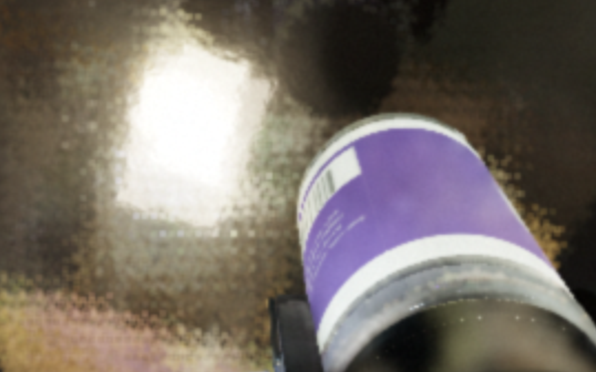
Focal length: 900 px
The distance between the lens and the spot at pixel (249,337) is three hundred seven millimetres.
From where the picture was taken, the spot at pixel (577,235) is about two hundred ninety-nine millimetres away.
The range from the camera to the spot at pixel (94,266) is two hundred ninety-four millimetres.
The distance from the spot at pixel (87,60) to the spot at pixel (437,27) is one hundred three millimetres.
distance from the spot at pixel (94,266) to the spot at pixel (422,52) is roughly one hundred twenty-five millimetres
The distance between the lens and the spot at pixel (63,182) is two hundred eighty-three millimetres.
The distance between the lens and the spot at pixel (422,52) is two hundred seventy-three millimetres.
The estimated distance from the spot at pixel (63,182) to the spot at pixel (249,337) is eighty-two millimetres.
